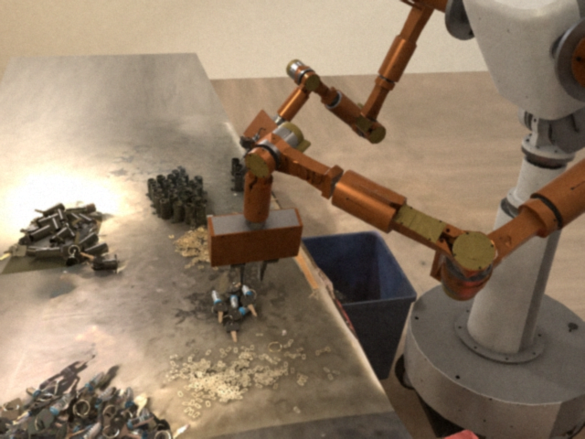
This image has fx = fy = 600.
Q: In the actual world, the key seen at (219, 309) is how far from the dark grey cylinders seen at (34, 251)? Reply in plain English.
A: Looks like 0.423 meters.
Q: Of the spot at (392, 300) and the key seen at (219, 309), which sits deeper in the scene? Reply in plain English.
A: Looks like the spot at (392, 300).
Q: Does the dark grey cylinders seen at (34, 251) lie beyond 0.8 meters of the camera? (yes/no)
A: Yes.
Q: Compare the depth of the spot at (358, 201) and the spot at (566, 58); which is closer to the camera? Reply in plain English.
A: The spot at (358, 201).
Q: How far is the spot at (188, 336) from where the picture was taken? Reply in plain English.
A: Depth: 1.053 meters.
